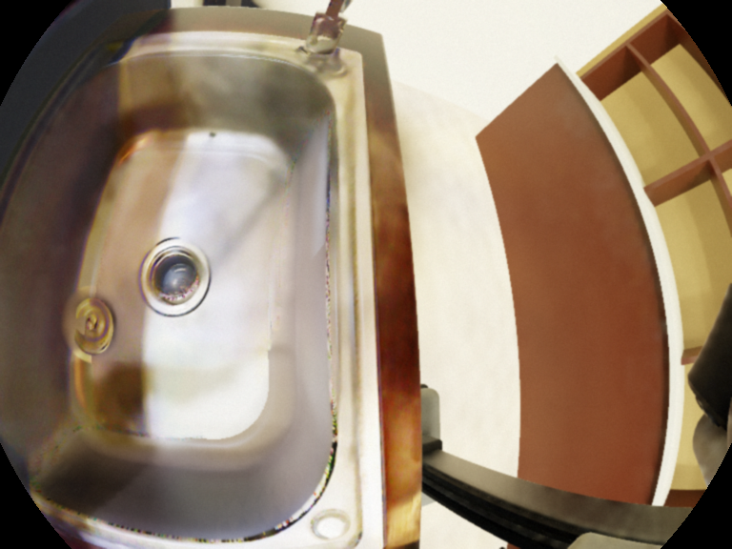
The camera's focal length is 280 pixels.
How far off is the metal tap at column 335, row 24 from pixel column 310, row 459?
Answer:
46.2 centimetres
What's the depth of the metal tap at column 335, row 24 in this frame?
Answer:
22.8 centimetres
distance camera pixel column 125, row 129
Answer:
28.6 centimetres
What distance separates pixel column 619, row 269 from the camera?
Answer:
82.6 centimetres
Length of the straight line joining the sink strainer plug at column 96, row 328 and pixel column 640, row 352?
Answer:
155.4 centimetres
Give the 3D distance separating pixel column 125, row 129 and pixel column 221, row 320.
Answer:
36.2 centimetres
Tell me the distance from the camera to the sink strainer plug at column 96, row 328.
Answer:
25.0 centimetres
